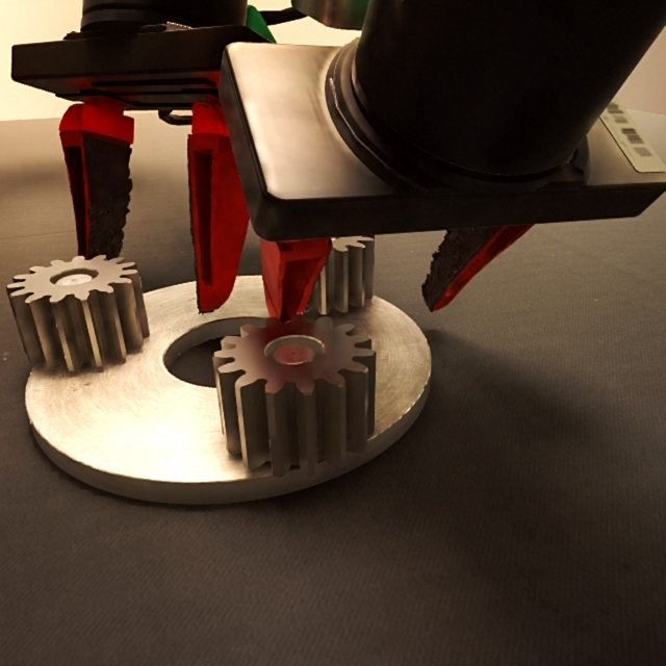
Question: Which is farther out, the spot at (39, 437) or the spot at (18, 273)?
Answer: the spot at (18, 273)

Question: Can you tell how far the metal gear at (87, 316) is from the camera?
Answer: 186 millimeters

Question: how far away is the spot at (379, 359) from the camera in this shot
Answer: 200 millimeters

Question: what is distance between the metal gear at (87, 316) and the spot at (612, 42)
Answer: 159 millimeters

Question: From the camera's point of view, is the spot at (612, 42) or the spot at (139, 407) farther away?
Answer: the spot at (139, 407)

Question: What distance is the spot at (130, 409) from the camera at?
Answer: 176 millimeters

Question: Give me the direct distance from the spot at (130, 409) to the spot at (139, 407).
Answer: 3 millimeters

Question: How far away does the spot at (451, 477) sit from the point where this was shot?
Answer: 159 millimeters

